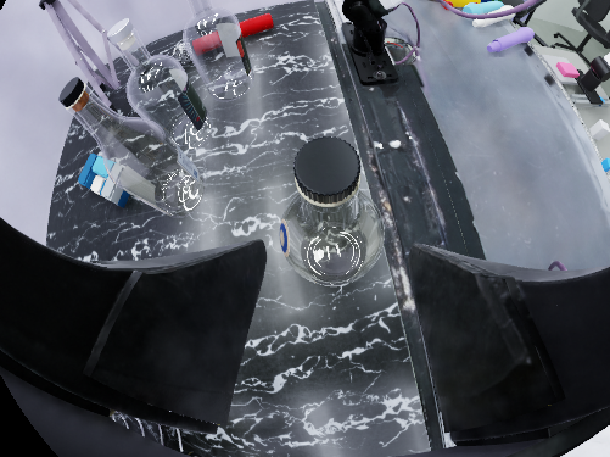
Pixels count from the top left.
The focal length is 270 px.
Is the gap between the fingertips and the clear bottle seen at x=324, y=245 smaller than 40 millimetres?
Nope.

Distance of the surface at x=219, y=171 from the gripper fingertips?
approx 344 millimetres

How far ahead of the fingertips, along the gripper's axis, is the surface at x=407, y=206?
Roughly 211 millimetres ahead of the tips.

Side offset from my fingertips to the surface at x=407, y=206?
For the surface at x=407, y=206: 92 millimetres to the right.

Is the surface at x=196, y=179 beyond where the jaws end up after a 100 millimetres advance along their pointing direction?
Yep.

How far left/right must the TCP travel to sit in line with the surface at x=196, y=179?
Looks like 206 millimetres to the left.

